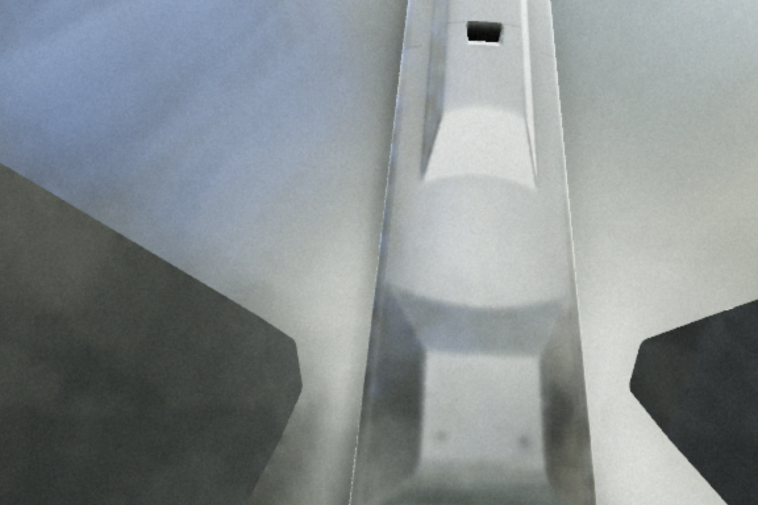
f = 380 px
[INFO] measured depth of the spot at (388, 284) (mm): 88
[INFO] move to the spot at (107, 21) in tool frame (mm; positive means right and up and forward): -125, +79, +107
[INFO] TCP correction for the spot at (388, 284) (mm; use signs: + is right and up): -16, +9
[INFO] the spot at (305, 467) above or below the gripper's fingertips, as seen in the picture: below
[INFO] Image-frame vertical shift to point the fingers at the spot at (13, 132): up
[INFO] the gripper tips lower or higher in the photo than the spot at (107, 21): lower
